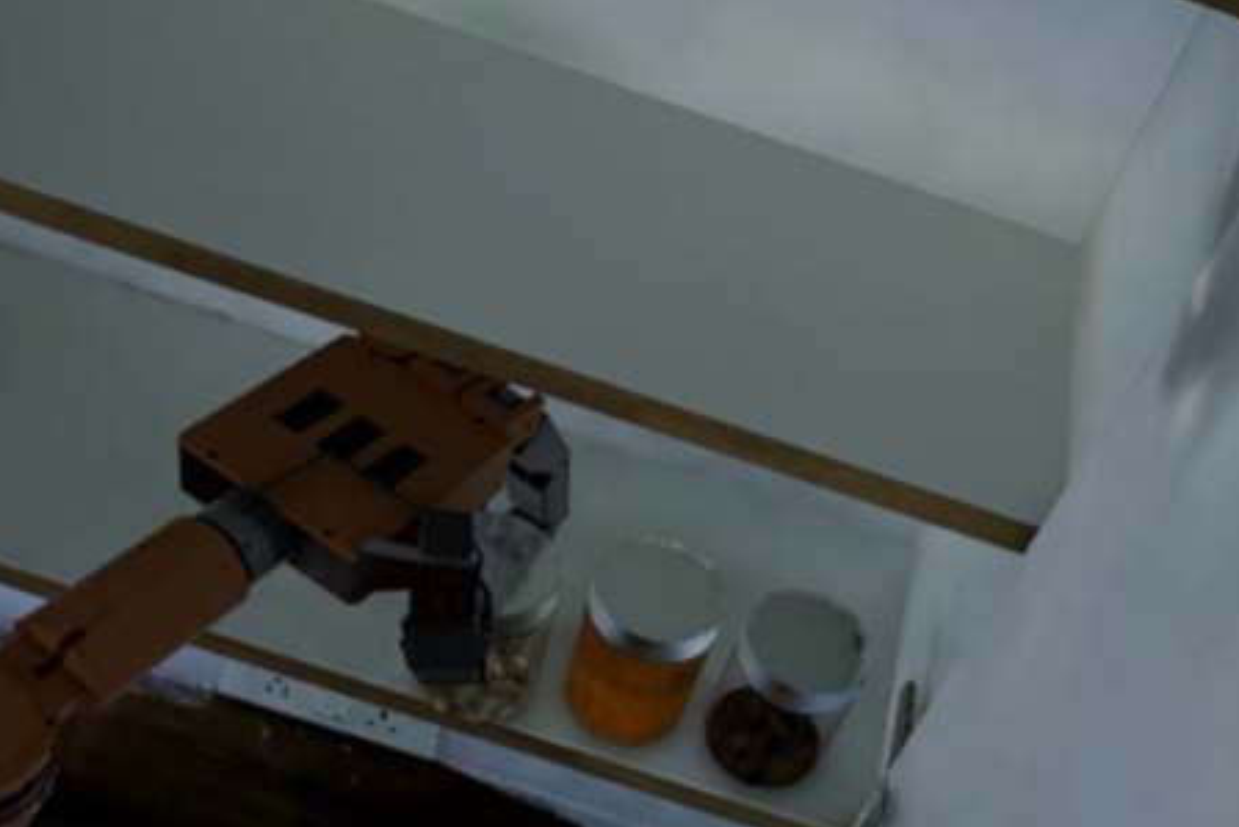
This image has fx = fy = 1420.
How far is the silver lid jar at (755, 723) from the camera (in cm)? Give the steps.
Physical size ≈ 8.0 cm
Edge pixels: (711, 701), (823, 757)
Size in pixels = √((823 − 711)² + (757 − 701)²) = 125 px
Distance from the camera = focal length × physical size / size in pixels = 1420 × 8.0 / 125 = 90.9 cm
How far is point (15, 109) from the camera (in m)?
0.714
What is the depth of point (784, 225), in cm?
82.0
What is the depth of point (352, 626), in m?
0.920
